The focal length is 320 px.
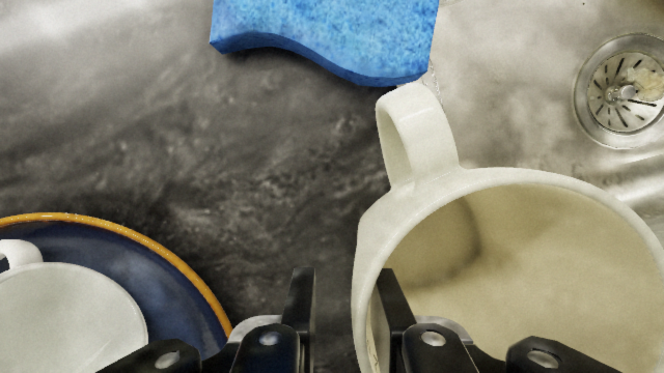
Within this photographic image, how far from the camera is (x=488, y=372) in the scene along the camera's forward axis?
6.2cm

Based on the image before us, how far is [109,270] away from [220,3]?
0.565 feet

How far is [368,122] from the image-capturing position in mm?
194

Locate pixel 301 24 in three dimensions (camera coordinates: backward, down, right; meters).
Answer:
(-0.166, -0.084, -0.016)

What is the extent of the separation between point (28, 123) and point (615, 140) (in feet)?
1.674

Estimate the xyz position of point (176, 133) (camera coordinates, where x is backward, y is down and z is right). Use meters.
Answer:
(-0.198, -0.033, -0.096)

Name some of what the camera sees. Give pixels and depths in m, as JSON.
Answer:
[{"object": "sink strainer", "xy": [628, 85], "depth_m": 0.336}]

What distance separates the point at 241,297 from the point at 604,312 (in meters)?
0.185

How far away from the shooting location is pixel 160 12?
189mm

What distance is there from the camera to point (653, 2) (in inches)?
12.59

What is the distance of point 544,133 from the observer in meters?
0.338

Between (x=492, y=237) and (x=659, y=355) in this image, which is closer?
(x=659, y=355)

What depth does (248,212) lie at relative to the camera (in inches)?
7.98

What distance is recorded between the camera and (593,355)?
11.2 cm

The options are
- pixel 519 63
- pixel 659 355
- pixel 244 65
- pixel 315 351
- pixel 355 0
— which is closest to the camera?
pixel 659 355

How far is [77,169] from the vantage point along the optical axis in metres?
0.202

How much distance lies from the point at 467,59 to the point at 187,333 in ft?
1.128

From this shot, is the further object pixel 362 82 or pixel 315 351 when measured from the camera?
pixel 315 351
